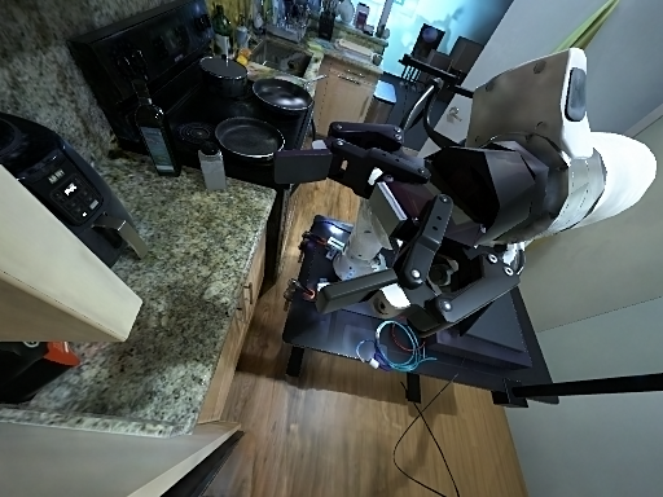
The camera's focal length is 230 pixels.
Q: When you look at this photo, can you tell me which of the two, the black frying pan at pixel column 257, row 146 or the dark oil bottle at pixel column 150, row 124, is positioned farther away from the camera that took it?
A: black frying pan
Q: Estimate how far from the lens the surface at column 47, row 154 is. Measure in mm. Number only.
A: 446
Q: Is the air fryer at pixel column 110, row 225 more in the foreground than the surface at column 569, row 133? (yes/no)
A: No.
Q: Does the camera see the surface at column 115, row 110 from a shorter distance than the pot at pixel column 224, row 89? (yes/no)
A: Yes.
Q: Between the surface at column 137, row 356 and the surface at column 368, row 333, which is at greater depth?
A: surface at column 368, row 333
